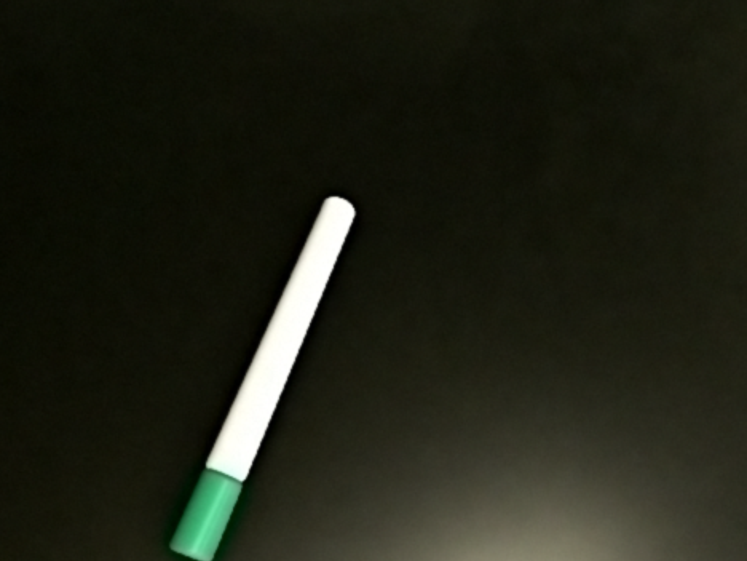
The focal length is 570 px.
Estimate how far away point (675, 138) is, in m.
0.328
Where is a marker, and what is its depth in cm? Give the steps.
Location: (273, 368)
Edge pixels: (188, 556), (347, 201)
Size in the image = sqrt((347 - 188)^2 + (556 - 201)^2) = 389 px
Real size ≈ 15.3 cm
Distance = focal length * real size / size in the image = 570 * 15.3 / 389 = 22.4 cm
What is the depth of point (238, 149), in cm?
27.8
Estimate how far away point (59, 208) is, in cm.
25.0
